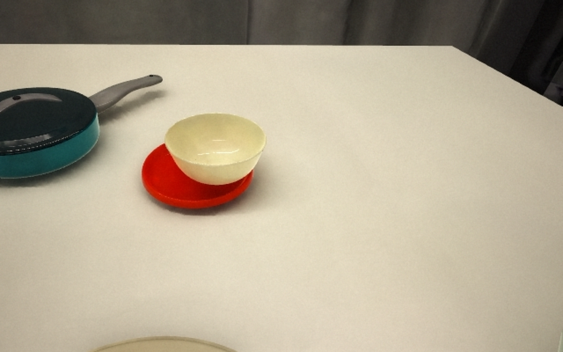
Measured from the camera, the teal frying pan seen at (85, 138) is 30.4 centimeters away.
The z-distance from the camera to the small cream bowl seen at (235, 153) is 32.1 centimeters.
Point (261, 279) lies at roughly 23.5 centimeters from the camera.
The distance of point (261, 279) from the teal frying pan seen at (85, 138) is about 19.8 centimeters.
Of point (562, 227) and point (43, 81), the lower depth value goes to point (562, 227).
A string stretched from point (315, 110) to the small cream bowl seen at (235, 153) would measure 15.2 centimeters.
